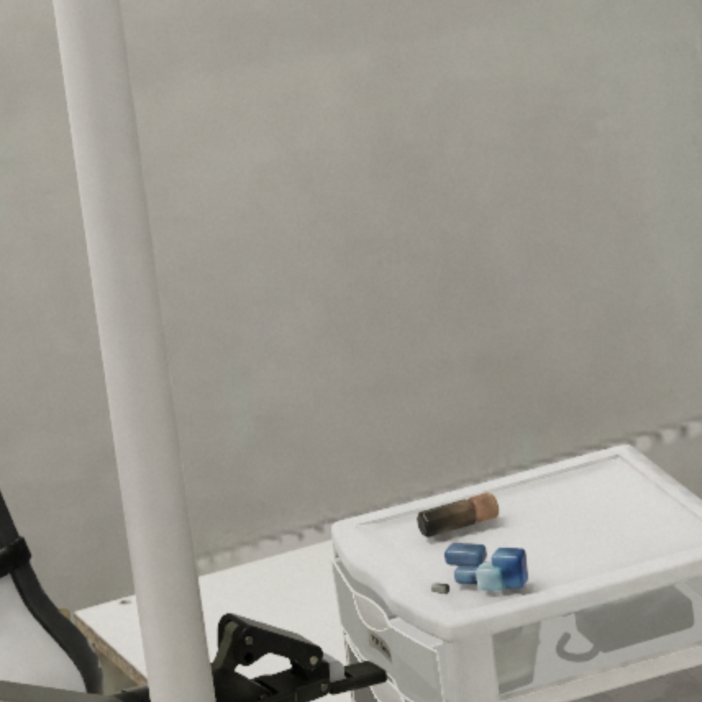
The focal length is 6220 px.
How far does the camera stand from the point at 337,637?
3909mm

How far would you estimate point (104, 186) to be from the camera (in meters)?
2.928

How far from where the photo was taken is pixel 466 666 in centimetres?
349.4

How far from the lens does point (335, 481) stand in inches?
188.83

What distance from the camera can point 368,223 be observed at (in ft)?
15.545

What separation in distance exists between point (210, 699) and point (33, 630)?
0.304 metres

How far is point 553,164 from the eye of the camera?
478.4cm

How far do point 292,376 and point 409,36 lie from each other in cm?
27.7

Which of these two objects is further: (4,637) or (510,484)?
(510,484)

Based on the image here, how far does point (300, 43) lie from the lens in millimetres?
4669

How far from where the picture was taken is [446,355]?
15.747ft

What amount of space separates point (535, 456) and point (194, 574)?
6.097 ft

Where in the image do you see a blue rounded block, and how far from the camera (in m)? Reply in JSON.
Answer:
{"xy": [466, 561], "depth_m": 3.528}

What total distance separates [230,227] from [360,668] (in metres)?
1.152

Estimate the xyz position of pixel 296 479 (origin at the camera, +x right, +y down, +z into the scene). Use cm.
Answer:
(-4.2, 9.9, 478.2)

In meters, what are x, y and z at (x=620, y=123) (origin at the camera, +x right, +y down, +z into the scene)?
(0.208, -0.175, 4.796)
